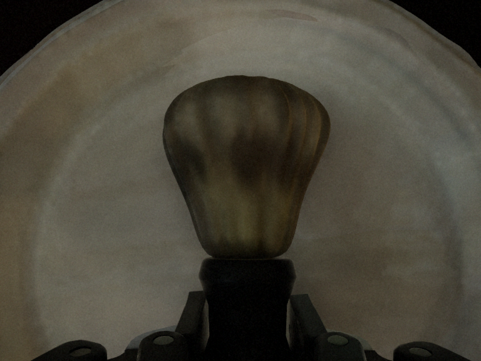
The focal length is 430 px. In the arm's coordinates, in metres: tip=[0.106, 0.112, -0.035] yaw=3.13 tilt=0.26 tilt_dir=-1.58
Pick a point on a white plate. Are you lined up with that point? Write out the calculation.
White plate: at (101, 7)
Going straight down, the gripper lands at: (246, 307)
Gap right in the picture ~ -0.065 m
Gap up in the picture ~ 0.131 m
Picture right, in the arm's axes = (cos(yaw), sin(yaw)) = (cos(3.13), sin(3.13)) = (-1.000, 0.012)
Picture up, in the arm's axes = (-sin(yaw), cos(yaw)) = (-0.012, -1.000)
Move = gap right * picture right + gap up * picture up = -0.065 * (-1.000, 0.012) + 0.131 * (-0.012, -1.000) = (0.063, -0.132) m
New position = tip + move = (0.106, 0.112) + (0.063, -0.132) = (0.169, -0.020) m
Distance to move = sqrt(0.063**2 + (-0.132)**2) = 0.146 m
Lined up (within 0.02 m)? 0.146 >= 0.02, so no
